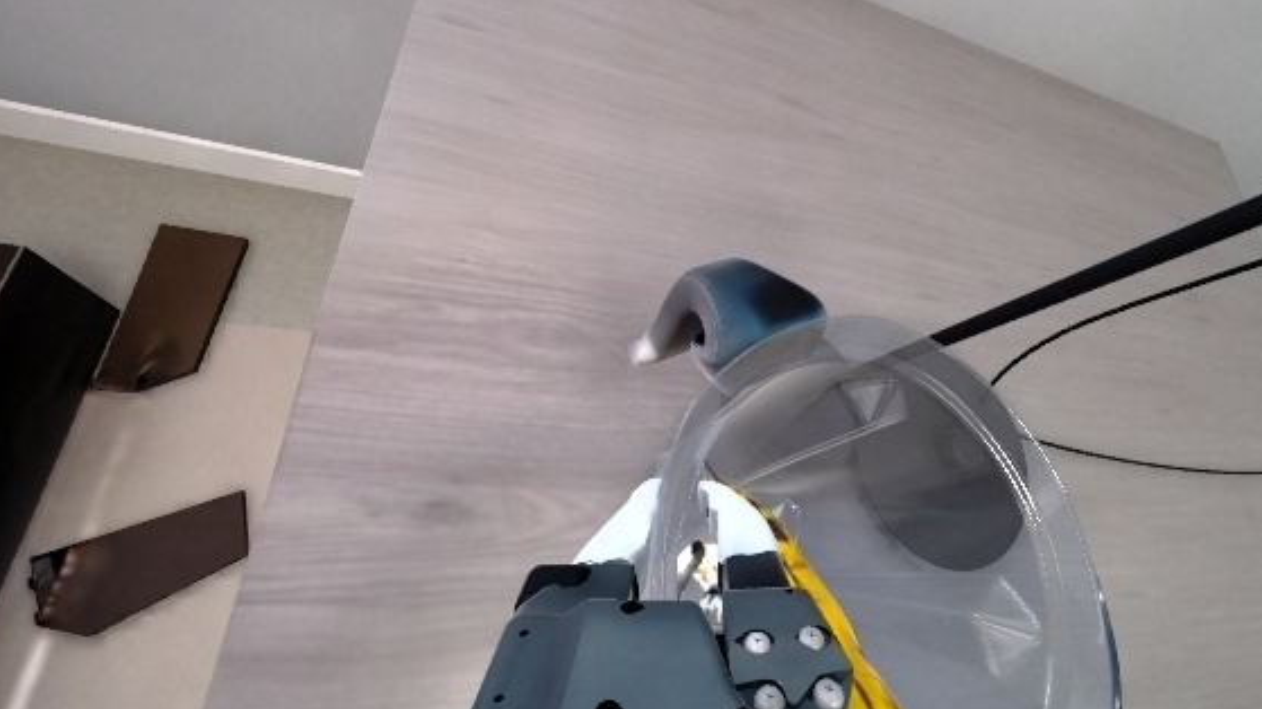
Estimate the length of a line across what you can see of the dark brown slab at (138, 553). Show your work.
Real size ≈ 11.8 cm
Opposite edges: (130, 526), (154, 602)
Size in pixels = √((154 - 130)² + (602 - 526)²) = 80 px
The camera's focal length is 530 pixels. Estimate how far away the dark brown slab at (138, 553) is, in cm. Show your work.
Depth = focal length × real size / size in pixels = 530 × 11.8 / 80 = 78.2 cm
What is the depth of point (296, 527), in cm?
28.0
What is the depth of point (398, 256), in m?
0.347
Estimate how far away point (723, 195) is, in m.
0.463
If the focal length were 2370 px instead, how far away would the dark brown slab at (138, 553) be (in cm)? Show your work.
Depth = focal length × real size / size in pixels = 2370 × 11.8 / 80 = 349.6 cm
